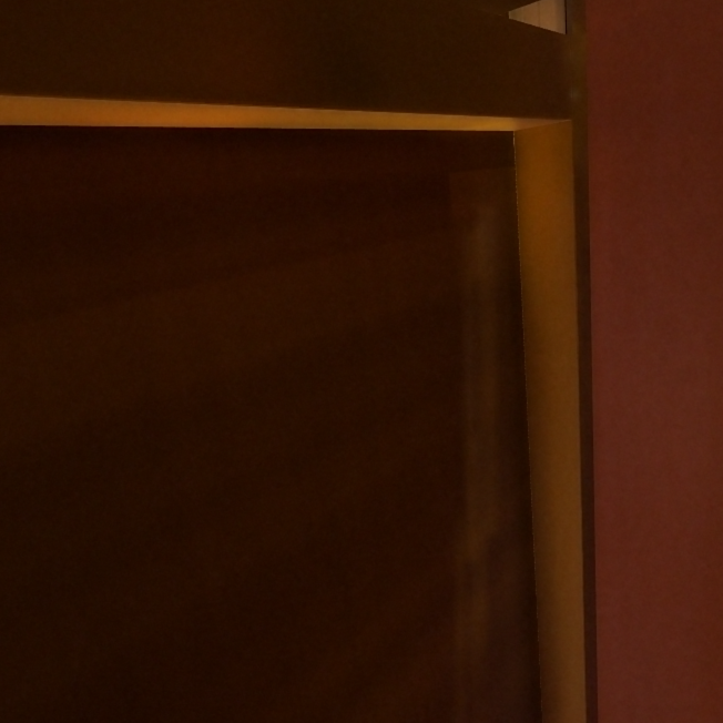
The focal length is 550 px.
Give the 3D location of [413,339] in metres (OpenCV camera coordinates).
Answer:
(0.022, -0.009, 0.231)

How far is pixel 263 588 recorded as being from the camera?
190mm

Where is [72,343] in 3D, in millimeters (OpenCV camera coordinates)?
(-71, -5, 139)

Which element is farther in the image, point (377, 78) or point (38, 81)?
point (377, 78)

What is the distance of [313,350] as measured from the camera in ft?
0.634

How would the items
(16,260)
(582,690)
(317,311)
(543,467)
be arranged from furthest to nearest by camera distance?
(582,690)
(543,467)
(317,311)
(16,260)

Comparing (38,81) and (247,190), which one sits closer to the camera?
(38,81)

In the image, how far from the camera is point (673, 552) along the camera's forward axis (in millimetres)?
280

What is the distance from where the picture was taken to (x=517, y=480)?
31.0 centimetres

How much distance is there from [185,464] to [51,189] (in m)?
0.081

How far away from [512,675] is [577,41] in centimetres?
34.3

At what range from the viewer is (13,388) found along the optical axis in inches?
5.16

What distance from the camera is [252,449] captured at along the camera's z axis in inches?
7.09

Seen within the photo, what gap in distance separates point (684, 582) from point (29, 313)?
1.023ft

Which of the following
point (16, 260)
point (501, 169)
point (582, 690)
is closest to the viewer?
point (16, 260)

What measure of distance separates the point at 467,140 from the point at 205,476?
0.586 feet

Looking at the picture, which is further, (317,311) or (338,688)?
(338,688)

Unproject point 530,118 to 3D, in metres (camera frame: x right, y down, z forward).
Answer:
(0.067, -0.097, 0.213)

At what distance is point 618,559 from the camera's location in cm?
30.4

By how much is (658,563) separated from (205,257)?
0.902ft

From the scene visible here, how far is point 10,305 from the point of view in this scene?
0.128 m

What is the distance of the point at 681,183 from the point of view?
0.229 metres

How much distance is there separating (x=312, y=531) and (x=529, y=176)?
7.43 inches
